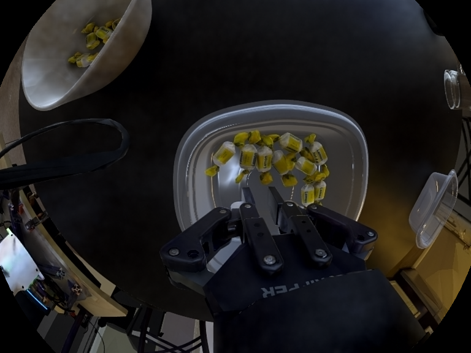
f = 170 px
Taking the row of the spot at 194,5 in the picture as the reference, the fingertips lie below it.
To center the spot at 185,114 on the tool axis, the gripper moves 70 mm left and 79 mm up.
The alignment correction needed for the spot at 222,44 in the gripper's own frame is 34 mm left and 151 mm up.
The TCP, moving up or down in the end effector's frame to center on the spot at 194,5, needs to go 206 mm up.
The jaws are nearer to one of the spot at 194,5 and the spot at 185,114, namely the spot at 185,114.
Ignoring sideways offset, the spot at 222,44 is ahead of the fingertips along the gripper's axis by 16 mm.
